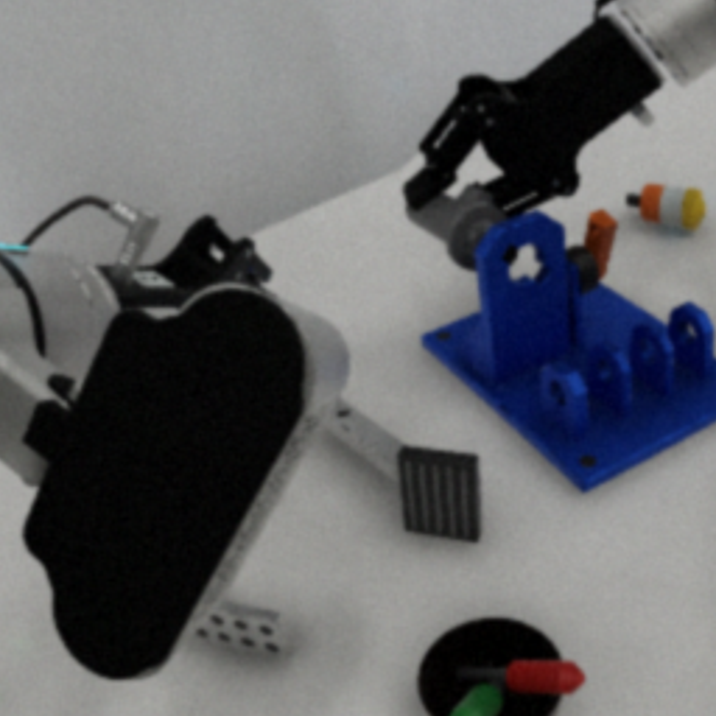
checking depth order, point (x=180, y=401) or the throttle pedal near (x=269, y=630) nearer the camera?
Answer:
point (x=180, y=401)
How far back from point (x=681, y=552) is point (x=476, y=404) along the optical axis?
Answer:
104 millimetres
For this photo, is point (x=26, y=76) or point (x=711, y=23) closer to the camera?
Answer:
point (x=711, y=23)
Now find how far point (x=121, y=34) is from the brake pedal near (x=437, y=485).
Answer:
412 millimetres
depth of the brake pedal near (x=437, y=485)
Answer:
350 millimetres
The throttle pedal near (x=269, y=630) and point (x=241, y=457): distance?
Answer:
169 millimetres
